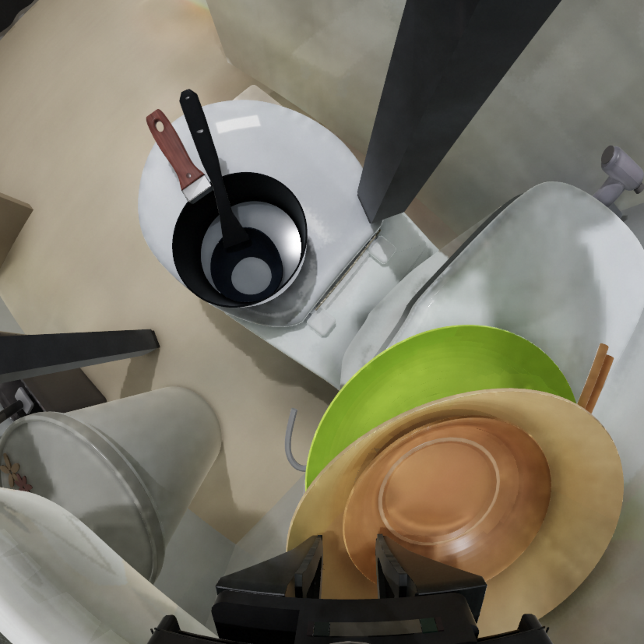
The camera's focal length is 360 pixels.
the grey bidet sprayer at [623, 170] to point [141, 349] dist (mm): 999
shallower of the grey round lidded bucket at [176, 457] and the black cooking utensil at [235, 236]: black cooking utensil
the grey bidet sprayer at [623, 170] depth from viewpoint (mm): 300
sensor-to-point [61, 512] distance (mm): 208
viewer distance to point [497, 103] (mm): 431
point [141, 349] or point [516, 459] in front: point [516, 459]
